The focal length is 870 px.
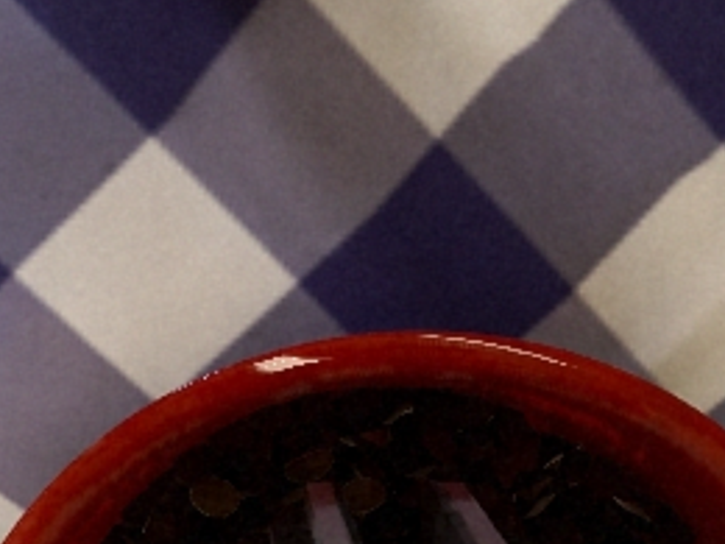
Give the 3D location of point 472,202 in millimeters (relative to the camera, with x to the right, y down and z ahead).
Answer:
(22, -14, 192)

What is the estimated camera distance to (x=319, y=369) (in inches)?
5.28

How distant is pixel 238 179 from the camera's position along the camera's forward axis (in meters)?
0.18

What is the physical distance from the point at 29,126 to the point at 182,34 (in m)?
0.04

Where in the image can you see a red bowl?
(62, 539)

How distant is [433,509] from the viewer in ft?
0.51

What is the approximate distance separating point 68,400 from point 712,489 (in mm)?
127

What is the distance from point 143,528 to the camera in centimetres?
16.7

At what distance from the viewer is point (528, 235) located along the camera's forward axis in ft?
0.64

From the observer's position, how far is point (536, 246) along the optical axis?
0.20m

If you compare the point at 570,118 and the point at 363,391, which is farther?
the point at 570,118

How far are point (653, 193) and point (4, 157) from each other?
0.443 feet

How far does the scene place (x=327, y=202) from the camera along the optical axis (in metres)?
0.19

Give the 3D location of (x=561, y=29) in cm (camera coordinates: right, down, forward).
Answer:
(3.8, -4.7, 19.0)

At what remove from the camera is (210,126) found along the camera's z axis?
0.18 meters
